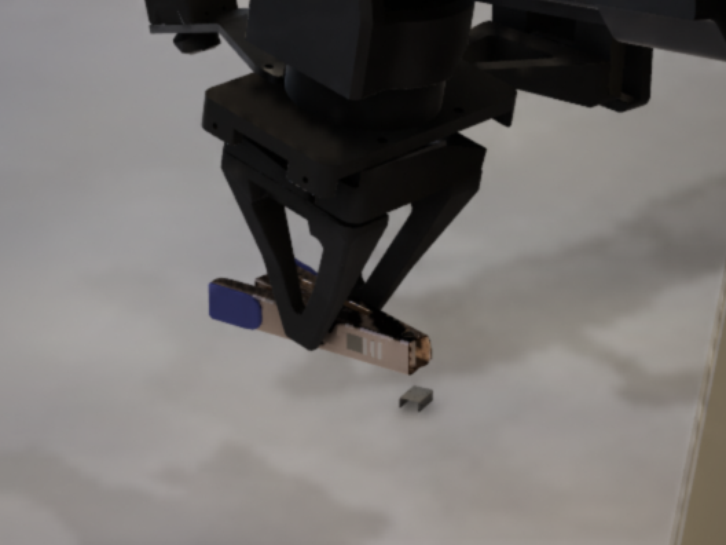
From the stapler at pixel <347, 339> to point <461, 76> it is 0.10 meters.
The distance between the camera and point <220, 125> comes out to 1.13 meters.
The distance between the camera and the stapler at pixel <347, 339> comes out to 1.18 meters.
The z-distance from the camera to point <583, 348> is 1.33 meters.
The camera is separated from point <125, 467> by 1.22 meters.
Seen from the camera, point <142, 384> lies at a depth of 1.29 meters.
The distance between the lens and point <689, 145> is 1.55 meters.
